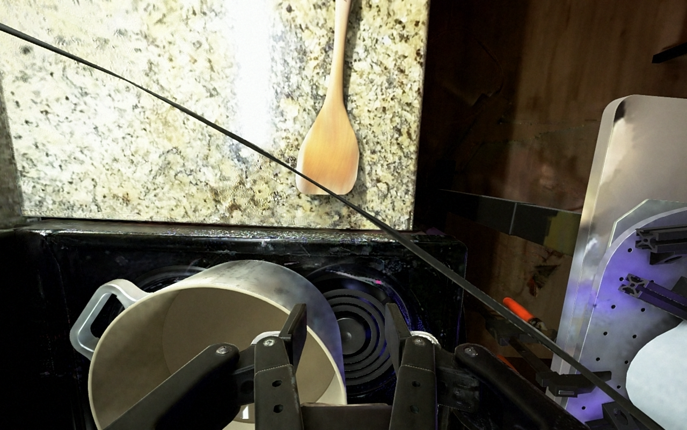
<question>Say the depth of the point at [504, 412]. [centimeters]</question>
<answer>roughly 8.0 cm</answer>
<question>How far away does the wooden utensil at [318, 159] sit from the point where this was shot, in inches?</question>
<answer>roughly 13.7 in</answer>
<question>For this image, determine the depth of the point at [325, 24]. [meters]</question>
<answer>roughly 0.337 m</answer>
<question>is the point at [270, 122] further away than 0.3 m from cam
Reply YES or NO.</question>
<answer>YES</answer>
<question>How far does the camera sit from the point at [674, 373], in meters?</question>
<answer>roughly 0.301 m</answer>
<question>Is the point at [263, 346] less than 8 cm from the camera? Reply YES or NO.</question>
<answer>NO</answer>
